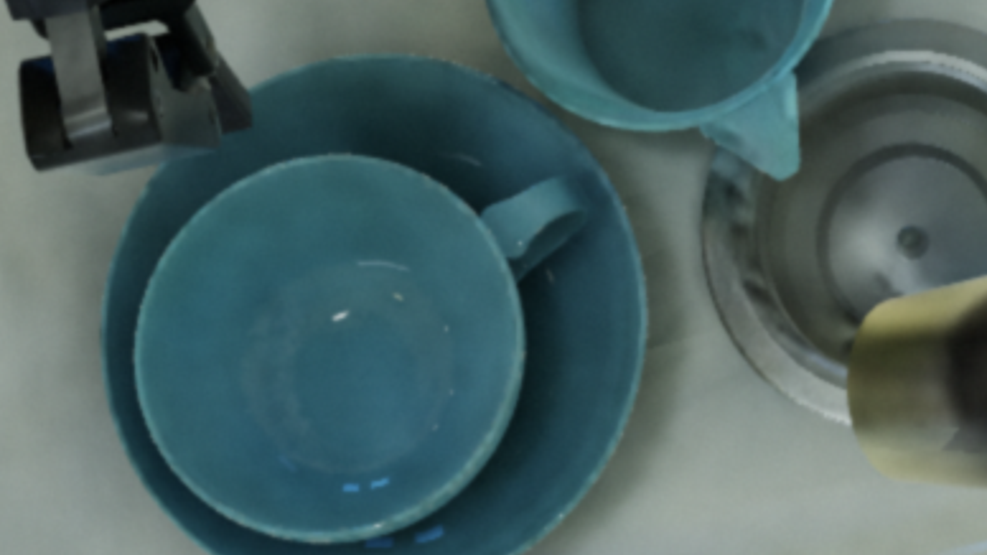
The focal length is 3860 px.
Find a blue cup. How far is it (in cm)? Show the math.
Location: (288, 398)
Endpoints: (257, 531), (404, 165)
Span in the image = √((404 − 257)² + (531 − 165)²) = 394 px
True span ≈ 10.2 cm
Depth = focal length × true span / span in the image = 3860 × 10.2 / 394 = 99.9 cm
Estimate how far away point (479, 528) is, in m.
1.023
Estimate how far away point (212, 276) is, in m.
1.031
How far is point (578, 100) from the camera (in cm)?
100.6
